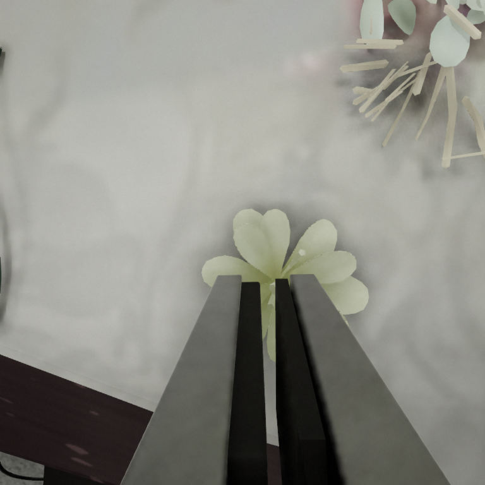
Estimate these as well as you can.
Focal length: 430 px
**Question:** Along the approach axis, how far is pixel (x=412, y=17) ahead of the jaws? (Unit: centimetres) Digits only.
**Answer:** 2.9

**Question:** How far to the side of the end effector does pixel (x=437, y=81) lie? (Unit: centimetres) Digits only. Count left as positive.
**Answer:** -3.3

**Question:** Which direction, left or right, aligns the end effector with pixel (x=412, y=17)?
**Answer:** right

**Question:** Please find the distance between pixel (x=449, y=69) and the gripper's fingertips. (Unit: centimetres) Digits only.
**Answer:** 5.7

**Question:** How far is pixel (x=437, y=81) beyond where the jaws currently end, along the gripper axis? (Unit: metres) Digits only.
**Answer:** 0.020

